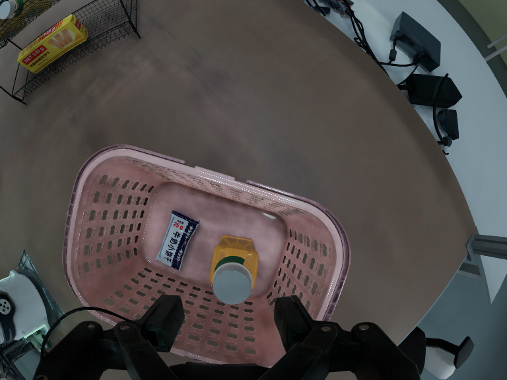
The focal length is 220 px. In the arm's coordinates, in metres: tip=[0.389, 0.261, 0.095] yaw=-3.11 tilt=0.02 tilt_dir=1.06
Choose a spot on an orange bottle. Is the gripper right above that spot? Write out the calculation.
Orange bottle: pixel (239, 249)
Going straight down, the gripper lands at: (231, 283)
Offset right in the image ≈ 0.008 m
Offset up in the image ≈ 0.022 m
Image right, in the arm's axes = (cos(yaw), sin(yaw)) = (cos(-3.11), sin(-3.11)) = (-1.000, -0.032)
Image up, in the arm's axes = (-sin(yaw), cos(yaw)) = (0.032, -1.000)
Move = offset right · image right + offset up · image up = 0.008 · (-1.000, -0.032) + 0.022 · (0.032, -1.000) = (-0.007, -0.022) m
Goal = tip + move = (0.389, 0.261) + (-0.007, -0.022) = (0.382, 0.239) m
Distance to move = √((-0.007)² + (-0.022)²) = 0.023 m
Lined up (within 0.02 m)? 0.023 ≥ 0.02, so no
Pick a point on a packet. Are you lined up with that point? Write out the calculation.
Packet: pixel (173, 249)
Going straight down, the gripper lands at: (231, 283)
Offset right in the image ≈ -0.098 m
Offset up in the image ≈ 0.003 m
Image right, in the arm's axes = (cos(yaw), sin(yaw)) = (cos(-3.11), sin(-3.11)) = (-1.000, -0.032)
Image up, in the arm's axes = (-sin(yaw), cos(yaw)) = (0.032, -1.000)
Move = offset right · image right + offset up · image up = -0.098 · (-1.000, -0.032) + 0.003 · (0.032, -1.000) = (0.098, 0.000) m
Goal = tip + move = (0.389, 0.261) + (0.098, 0.000) = (0.487, 0.261) m
Distance to move = √(0.098² + 0.000²) = 0.098 m
Lined up (within 0.02 m)? 0.098 ≥ 0.02, so no
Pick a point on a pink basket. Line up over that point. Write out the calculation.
Pink basket: pixel (263, 218)
Going straight down, the gripper lands at: (231, 283)
Offset right in the image ≈ 0.047 m
Offset up in the image ≈ 0.052 m
Image right, in the arm's axes = (cos(yaw), sin(yaw)) = (cos(-3.11), sin(-3.11)) = (-1.000, -0.032)
Image up, in the arm's axes = (-sin(yaw), cos(yaw)) = (0.032, -1.000)
Move = offset right · image right + offset up · image up = 0.047 · (-1.000, -0.032) + 0.052 · (0.032, -1.000) = (-0.045, -0.054) m
Goal = tip + move = (0.389, 0.261) + (-0.045, -0.054) = (0.344, 0.207) m
Distance to move = √((-0.045)² + (-0.054)²) = 0.070 m
Lined up before the move (within 0.02 m)? 0.070 ≥ 0.02, so no
